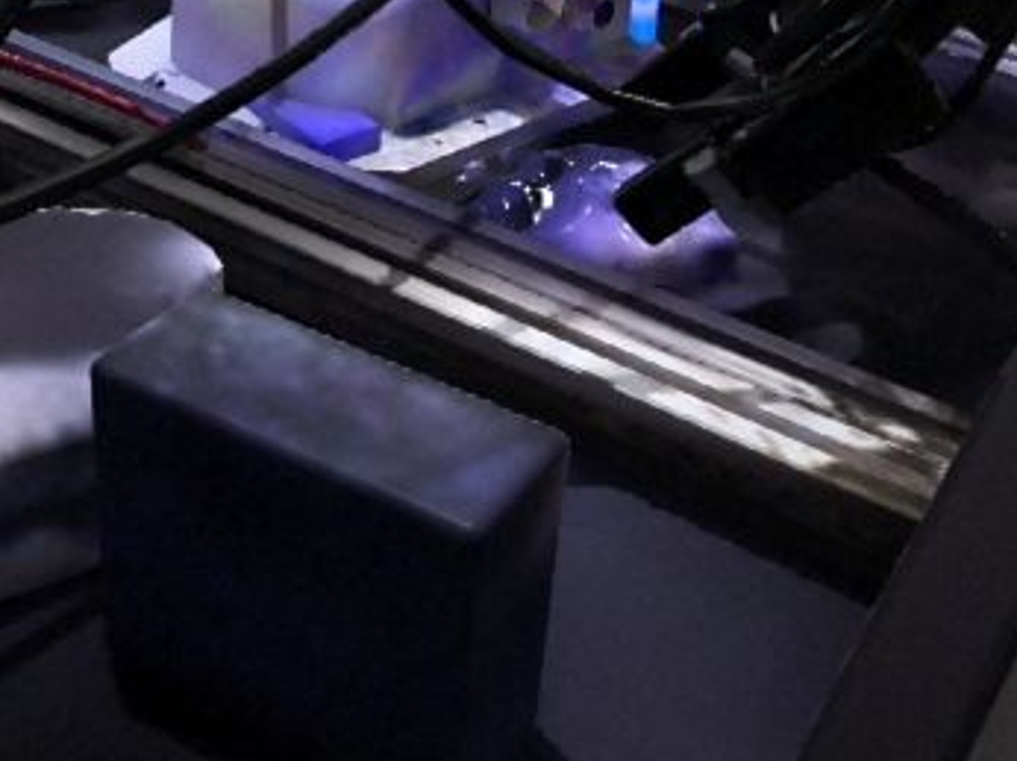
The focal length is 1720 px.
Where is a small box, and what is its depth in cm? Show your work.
Position in the image: (380, 556)
Edges: (94, 462), (546, 647)
Span in the image = √((546 − 94)² + (647 − 462)²) = 488 px
True span ≈ 10.6 cm
Distance = focal length × true span ÷ span in the image = 1720 × 10.6 ÷ 488 = 37.4 cm
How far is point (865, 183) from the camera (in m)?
0.640
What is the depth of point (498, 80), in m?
0.618
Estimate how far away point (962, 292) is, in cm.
57.9
